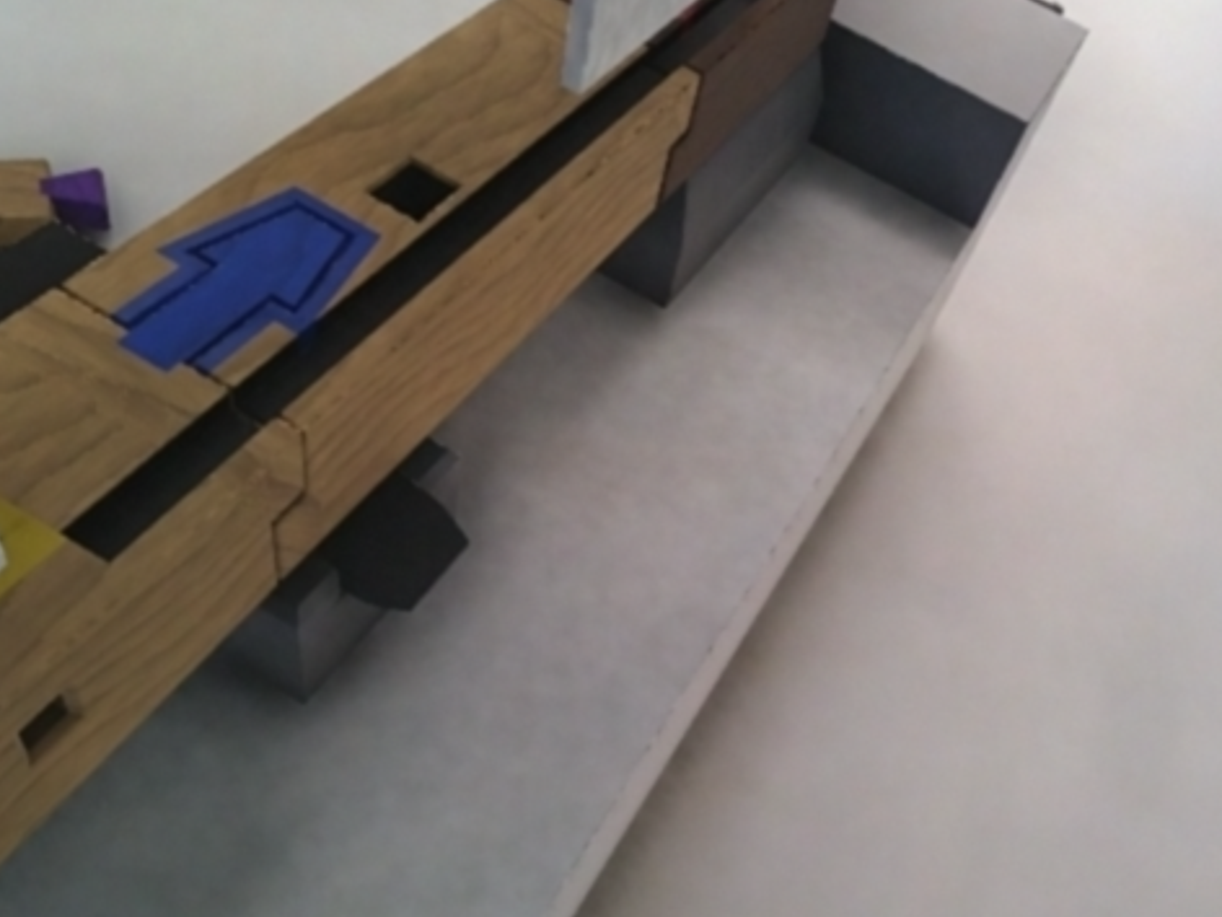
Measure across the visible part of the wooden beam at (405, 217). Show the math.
Physical span ≈ 4.4 cm
Edge pixels: (324, 111), (509, 354)
Apparent span = √((509 − 324)² + (354 − 111)²) = 305 px
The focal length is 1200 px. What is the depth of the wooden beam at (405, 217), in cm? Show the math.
Distance from the camera = focal length × physical span ÷ apparent span = 1200 × 4.4 ÷ 305 = 17.3 cm
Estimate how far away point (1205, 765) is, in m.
0.313
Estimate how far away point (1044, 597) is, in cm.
33.2
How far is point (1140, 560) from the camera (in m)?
0.350
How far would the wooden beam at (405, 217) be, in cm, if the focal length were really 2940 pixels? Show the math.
Distance from the camera = focal length × physical span ÷ apparent span = 2940 × 4.4 ÷ 305 = 42.4 cm
